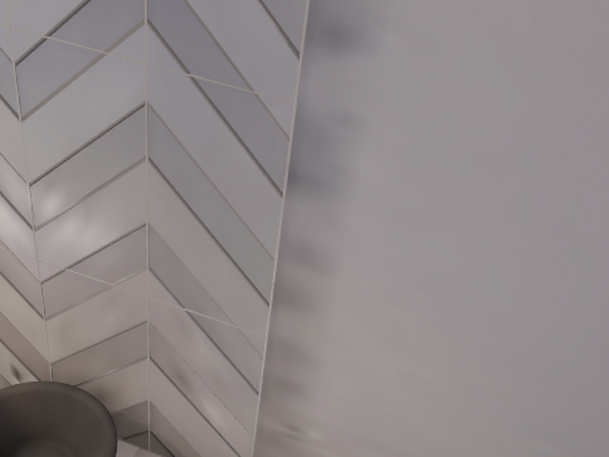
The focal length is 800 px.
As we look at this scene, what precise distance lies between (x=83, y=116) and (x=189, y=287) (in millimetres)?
224

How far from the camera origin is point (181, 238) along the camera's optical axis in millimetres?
853

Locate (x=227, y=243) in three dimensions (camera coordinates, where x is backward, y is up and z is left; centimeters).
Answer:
(-83.8, -1.6, 8.4)

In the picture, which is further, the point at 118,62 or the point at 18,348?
the point at 18,348

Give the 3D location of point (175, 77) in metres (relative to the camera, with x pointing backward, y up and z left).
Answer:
(-0.740, 0.141, 0.122)

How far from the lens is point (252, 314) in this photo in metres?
0.883

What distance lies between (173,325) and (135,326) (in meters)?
0.056

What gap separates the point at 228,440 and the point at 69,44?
1.778ft

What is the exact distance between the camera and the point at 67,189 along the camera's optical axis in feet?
2.854

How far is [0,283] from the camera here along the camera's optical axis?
3.286 ft

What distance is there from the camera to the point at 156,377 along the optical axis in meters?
1.004

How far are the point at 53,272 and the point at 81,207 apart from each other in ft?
0.406

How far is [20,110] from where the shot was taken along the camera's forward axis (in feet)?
2.710

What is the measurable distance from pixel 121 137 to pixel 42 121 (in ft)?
0.304

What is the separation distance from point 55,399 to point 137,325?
0.572 feet

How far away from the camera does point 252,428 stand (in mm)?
999

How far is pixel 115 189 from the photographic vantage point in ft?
2.771

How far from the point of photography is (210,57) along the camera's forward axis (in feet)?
2.355

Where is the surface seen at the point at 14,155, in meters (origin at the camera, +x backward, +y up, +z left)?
(-0.865, 0.080, 0.321)
